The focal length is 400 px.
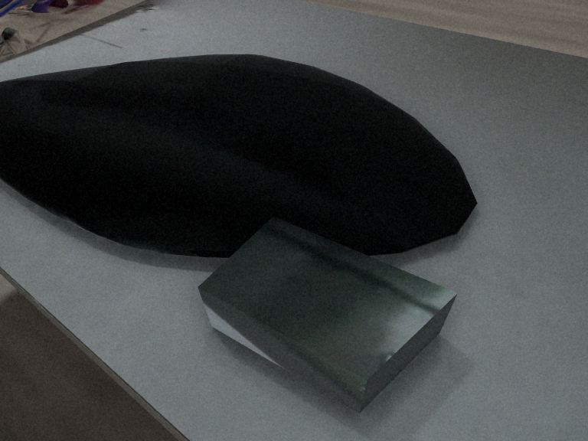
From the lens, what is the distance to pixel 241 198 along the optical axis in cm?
16.8

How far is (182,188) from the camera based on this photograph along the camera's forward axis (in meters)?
0.17

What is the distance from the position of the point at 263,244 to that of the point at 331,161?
6.0 centimetres

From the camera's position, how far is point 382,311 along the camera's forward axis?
0.394ft

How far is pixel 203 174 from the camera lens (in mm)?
177

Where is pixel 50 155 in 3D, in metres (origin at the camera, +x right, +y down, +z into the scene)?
(-0.118, -0.032, 0.195)

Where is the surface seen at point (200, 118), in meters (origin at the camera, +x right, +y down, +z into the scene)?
(-0.048, -0.053, 0.207)

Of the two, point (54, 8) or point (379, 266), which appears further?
point (54, 8)

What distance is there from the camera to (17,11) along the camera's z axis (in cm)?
118.6

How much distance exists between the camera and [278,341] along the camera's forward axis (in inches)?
4.80

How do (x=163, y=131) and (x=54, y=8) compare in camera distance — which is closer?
(x=163, y=131)

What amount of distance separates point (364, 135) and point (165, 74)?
13.2cm

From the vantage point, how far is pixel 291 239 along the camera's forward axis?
0.14 metres

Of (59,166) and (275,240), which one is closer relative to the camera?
(275,240)

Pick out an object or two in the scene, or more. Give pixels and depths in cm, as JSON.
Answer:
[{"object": "grey box", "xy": [338, 325], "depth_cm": 11.8}]

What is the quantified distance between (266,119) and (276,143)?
23 mm

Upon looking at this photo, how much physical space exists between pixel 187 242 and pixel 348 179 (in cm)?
7.3

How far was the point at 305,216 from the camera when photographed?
0.534ft
